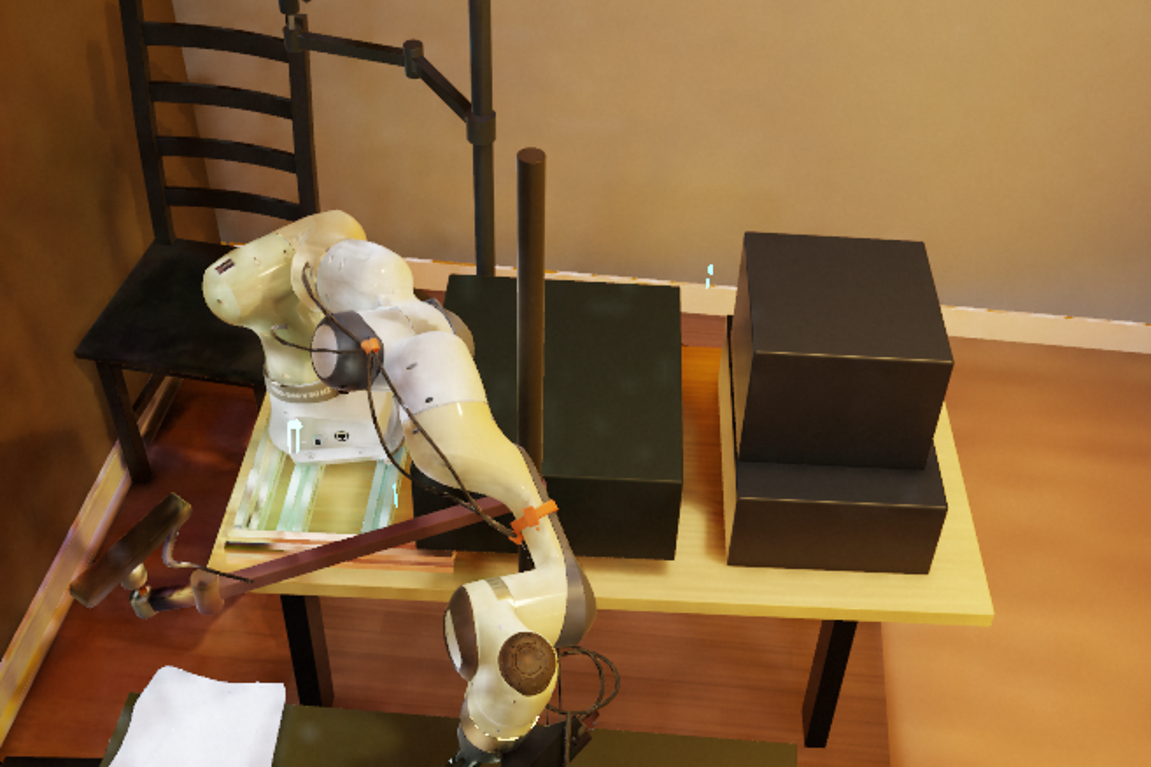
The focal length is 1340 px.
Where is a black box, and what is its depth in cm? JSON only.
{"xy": [817, 321], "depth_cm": 197.0}
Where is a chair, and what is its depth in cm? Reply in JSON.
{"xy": [165, 300], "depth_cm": 298.2}
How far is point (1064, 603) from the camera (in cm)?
306.8
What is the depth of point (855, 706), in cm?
282.7
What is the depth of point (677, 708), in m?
2.797
